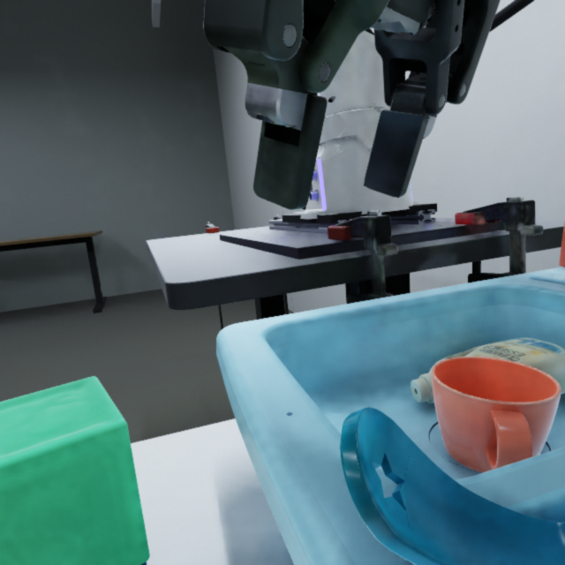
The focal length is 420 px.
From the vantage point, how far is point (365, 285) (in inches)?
22.89

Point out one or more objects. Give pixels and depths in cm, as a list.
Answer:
- orange mug [489,405]: 18.7 cm

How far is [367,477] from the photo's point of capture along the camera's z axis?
0.081 meters

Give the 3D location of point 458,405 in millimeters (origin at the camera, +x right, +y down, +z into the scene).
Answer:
(82, 58, 197)

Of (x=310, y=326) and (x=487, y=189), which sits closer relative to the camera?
(x=310, y=326)

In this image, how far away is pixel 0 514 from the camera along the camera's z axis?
12.1 cm

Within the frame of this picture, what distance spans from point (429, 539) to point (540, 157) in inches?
47.05

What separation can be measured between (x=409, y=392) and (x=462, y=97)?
0.181 m

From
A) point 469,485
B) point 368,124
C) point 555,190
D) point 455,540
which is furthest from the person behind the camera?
point 555,190

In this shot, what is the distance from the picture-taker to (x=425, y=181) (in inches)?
58.39

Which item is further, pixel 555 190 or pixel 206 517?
pixel 555 190

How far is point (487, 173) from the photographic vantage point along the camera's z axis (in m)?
1.212

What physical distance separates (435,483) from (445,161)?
1440 mm

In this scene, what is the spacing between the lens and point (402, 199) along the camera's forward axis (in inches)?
23.24

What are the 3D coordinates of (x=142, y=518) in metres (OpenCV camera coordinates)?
(-0.048, 0.081, 0.144)

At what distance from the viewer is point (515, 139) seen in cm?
110.7

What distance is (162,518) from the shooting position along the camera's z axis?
244 mm

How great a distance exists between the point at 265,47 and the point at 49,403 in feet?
0.472
